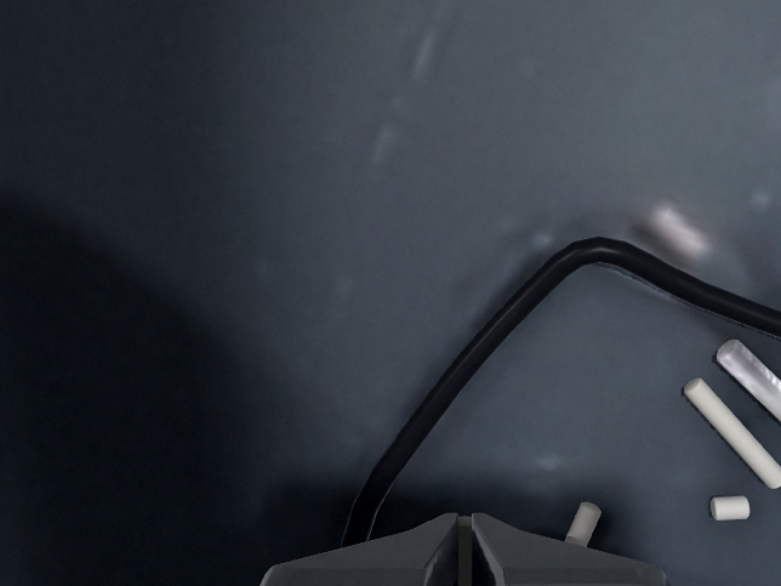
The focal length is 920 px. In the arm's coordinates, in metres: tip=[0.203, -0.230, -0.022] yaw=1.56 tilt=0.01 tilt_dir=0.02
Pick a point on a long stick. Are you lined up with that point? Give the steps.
Long stick: at (737, 365)
Spot straight below the gripper: (465, 516)
Offset right in the image ≈ 0.054 m
Offset up in the image ≈ 0.035 m
Image right, in the arm's axes = (cos(yaw), sin(yaw)) = (cos(1.56), sin(1.56)) = (0.011, 1.000)
Image up, in the arm's axes = (-sin(yaw), cos(yaw)) = (-1.000, 0.011)
Move = offset right × image right + offset up × image up = 0.054 × (0.011, 1.000) + 0.035 × (-1.000, 0.011) = (-0.034, 0.054) m
Target = tip + move = (0.203, -0.230) + (-0.034, 0.054) = (0.169, -0.176) m
Distance to move = √((-0.034)² + 0.054²) = 0.064 m
Lined up (within 0.02 m)? 0.064 ≥ 0.02, so no
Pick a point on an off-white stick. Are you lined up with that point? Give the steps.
Off-white stick: at (588, 518)
Spot straight below the gripper: (465, 516)
Offset right in the image ≈ 0.025 m
Offset up in the image ≈ 0.001 m
Image right, in the arm's axes = (cos(yaw), sin(yaw)) = (cos(1.56), sin(1.56)) = (0.011, 1.000)
Image up, in the arm's axes = (-sin(yaw), cos(yaw)) = (-1.000, 0.011)
Move = offset right × image right + offset up × image up = 0.025 × (0.011, 1.000) + 0.001 × (-1.000, 0.011) = (-0.001, 0.025) m
Target = tip + move = (0.203, -0.230) + (-0.001, 0.025) = (0.202, -0.205) m
Distance to move = √((-0.001)² + 0.025²) = 0.025 m
Lined up (within 0.02 m)? 0.025 ≥ 0.02, so no
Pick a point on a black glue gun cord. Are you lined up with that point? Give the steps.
Black glue gun cord: at (662, 280)
Spot straight below the gripper: (465, 516)
Offset right in the image ≈ 0.038 m
Offset up in the image ≈ 0.051 m
Image right, in the arm's axes = (cos(yaw), sin(yaw)) = (cos(1.56), sin(1.56)) = (0.011, 1.000)
Image up, in the arm's axes = (-sin(yaw), cos(yaw)) = (-1.000, 0.011)
Move = offset right × image right + offset up × image up = 0.038 × (0.011, 1.000) + 0.051 × (-1.000, 0.011) = (-0.051, 0.039) m
Target = tip + move = (0.203, -0.230) + (-0.051, 0.039) = (0.152, -0.191) m
Distance to move = √((-0.051)² + 0.039²) = 0.064 m
Lined up (within 0.02 m)? 0.064 ≥ 0.02, so no
